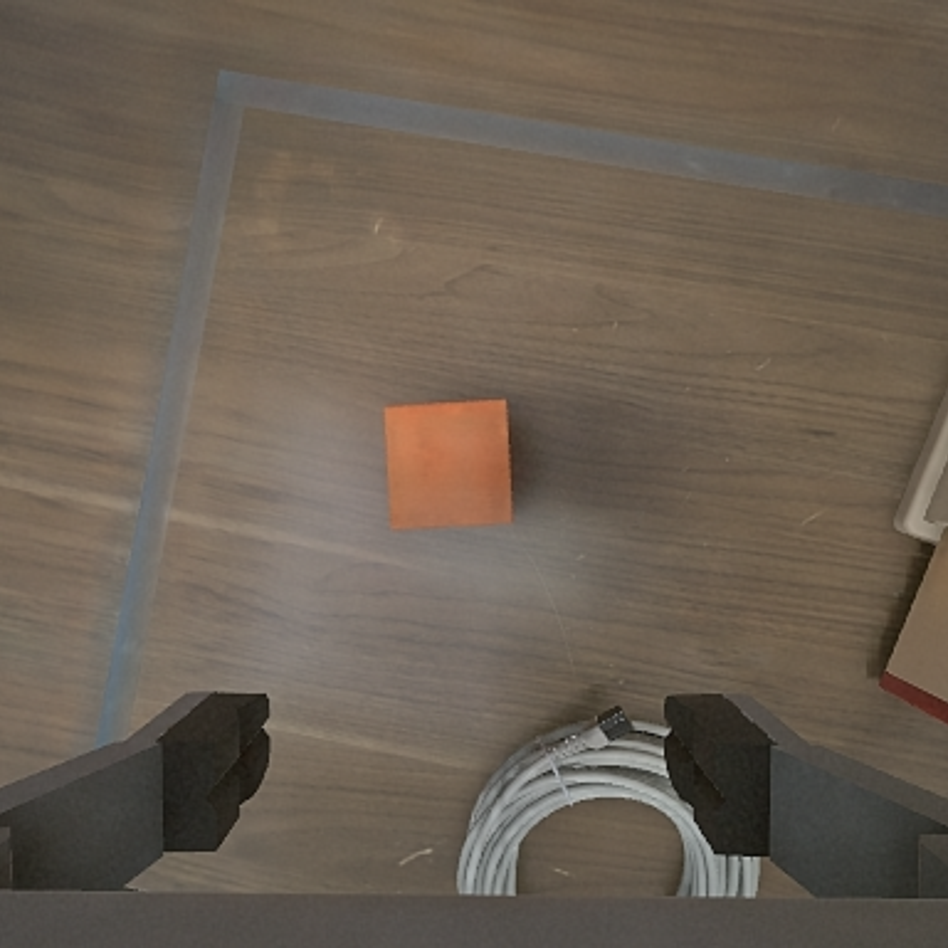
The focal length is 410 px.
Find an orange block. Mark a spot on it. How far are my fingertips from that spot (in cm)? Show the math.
Where the fingertips would meet: pixel (466, 723), depth ≈ 8.4 cm
Orange block: pixel (440, 475), depth ≈ 17.9 cm
Forward = object depth - fingertip depth = 17.9 - 8.4 = 9.5 cm
Right of the fingertips ≈ -1.2 cm
Down from the fingertips ≈ -5.0 cm
Distance = sqrt(forward^2 + right^2 + down^2) = sqrt(9.5^2 + (-1.2)^2 + (-5.0)^2) = 10.8 cm
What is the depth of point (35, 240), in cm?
23.4
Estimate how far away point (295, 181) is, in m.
0.231
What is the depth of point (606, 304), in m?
0.228
